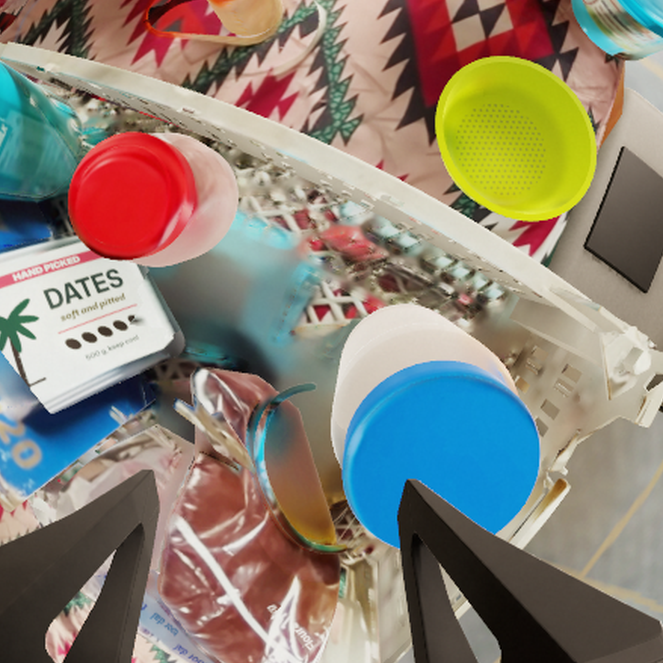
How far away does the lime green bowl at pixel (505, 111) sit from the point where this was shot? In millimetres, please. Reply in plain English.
The depth of the lime green bowl at pixel (505, 111) is 290 mm.
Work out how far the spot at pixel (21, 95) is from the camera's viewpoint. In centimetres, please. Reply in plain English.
The spot at pixel (21, 95) is at a depth of 21.6 cm.
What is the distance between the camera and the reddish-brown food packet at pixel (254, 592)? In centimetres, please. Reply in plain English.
In camera coordinates, the reddish-brown food packet at pixel (254, 592) has a depth of 19.4 cm.
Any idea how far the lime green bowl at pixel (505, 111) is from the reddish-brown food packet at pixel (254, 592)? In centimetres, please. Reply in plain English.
A straight line from the lime green bowl at pixel (505, 111) to the reddish-brown food packet at pixel (254, 592) would be 35.8 cm long.
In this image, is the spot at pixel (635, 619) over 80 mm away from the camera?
Nope.
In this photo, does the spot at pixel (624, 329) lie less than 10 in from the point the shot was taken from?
Yep.
